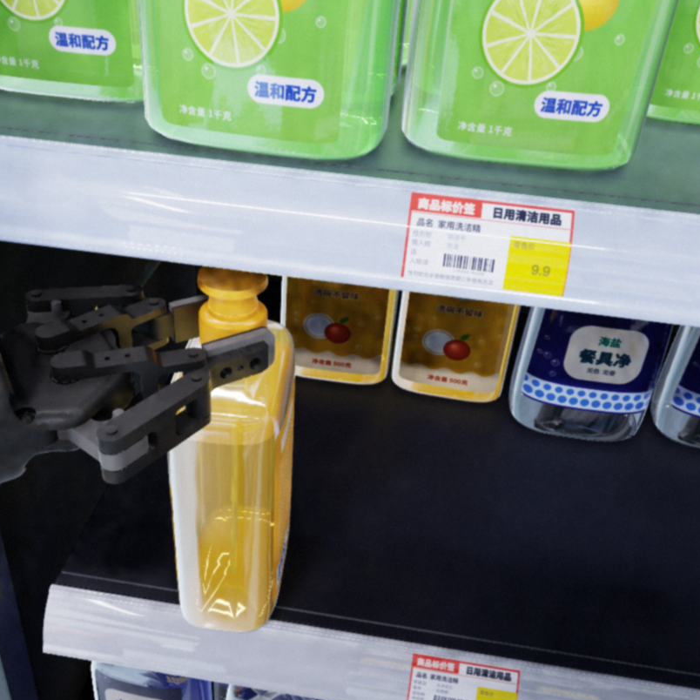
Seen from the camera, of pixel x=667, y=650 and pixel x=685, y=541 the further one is pixel x=685, y=541.
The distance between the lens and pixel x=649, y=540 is 21.9 in.
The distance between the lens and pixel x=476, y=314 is 24.2 in.
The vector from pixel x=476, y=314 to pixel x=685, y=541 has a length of 9.0 in.
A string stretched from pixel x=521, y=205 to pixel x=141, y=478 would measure 15.1 in.
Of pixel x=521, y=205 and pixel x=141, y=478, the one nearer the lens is pixel x=521, y=205.
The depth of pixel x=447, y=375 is 25.7 in.
